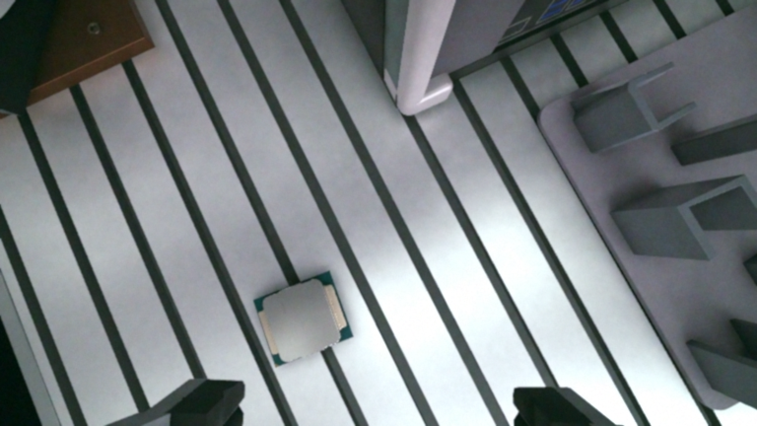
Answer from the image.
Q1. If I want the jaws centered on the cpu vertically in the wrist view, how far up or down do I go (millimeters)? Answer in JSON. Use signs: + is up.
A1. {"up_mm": 3}

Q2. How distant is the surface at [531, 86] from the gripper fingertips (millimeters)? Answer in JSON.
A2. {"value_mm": 211}

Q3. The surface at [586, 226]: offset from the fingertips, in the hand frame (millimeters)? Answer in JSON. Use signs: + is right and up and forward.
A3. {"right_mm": 140, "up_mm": 56, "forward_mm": 96}

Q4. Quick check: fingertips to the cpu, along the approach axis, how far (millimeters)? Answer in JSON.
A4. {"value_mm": 89}

